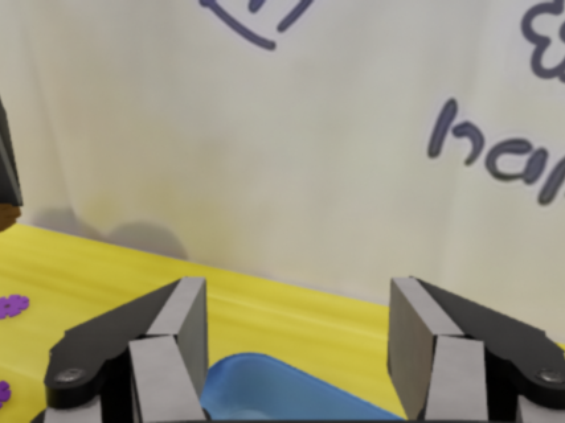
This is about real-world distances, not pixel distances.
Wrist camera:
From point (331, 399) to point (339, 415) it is one centimetre.
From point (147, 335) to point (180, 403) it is three centimetres.
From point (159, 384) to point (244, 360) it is twenty-three centimetres.
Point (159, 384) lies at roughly eight centimetres from the camera.
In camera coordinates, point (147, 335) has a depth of nine centimetres.
